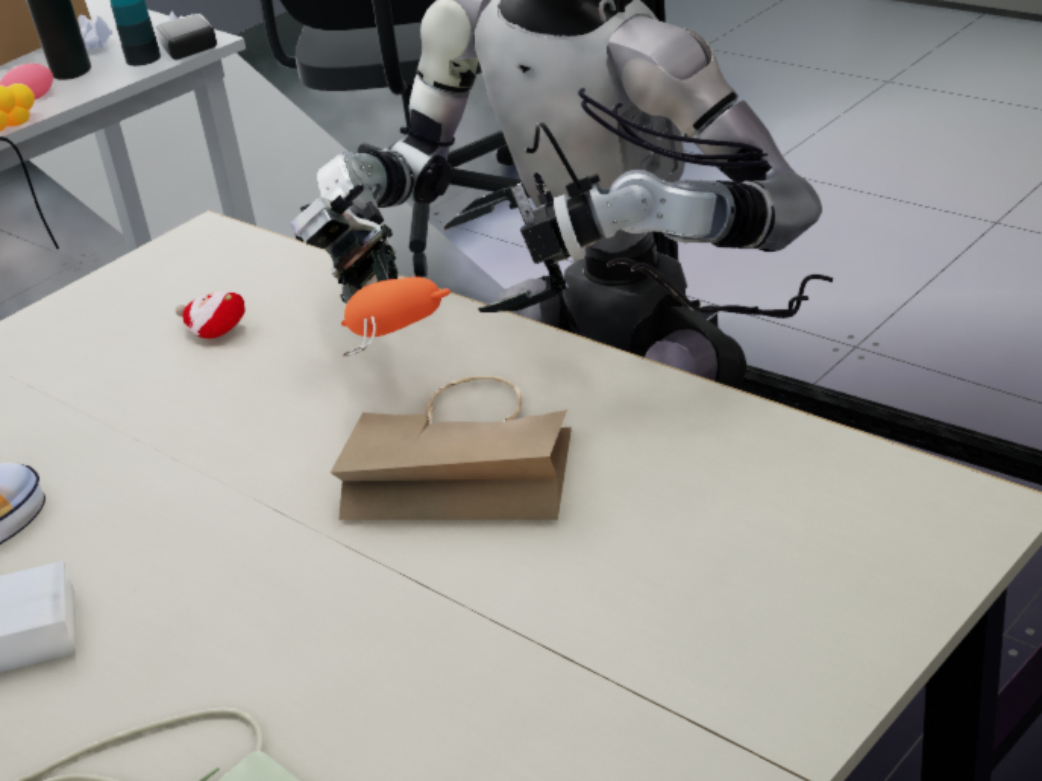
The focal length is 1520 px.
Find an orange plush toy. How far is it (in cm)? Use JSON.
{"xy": [376, 319], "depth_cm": 148.1}
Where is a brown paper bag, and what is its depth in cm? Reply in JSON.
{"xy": [473, 461], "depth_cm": 138.3}
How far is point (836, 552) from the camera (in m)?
1.313
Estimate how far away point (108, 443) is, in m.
1.597
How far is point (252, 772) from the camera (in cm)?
115.4
